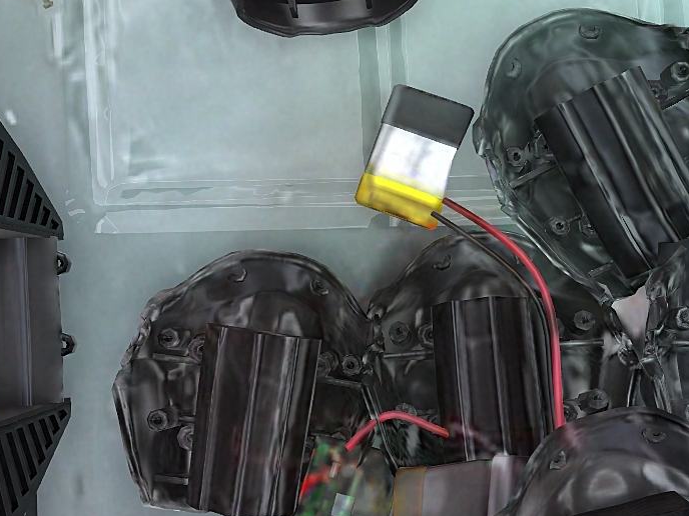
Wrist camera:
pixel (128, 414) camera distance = 19.0 centimeters
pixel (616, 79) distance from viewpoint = 17.9 centimeters
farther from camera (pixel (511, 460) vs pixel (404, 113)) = pixel (404, 113)
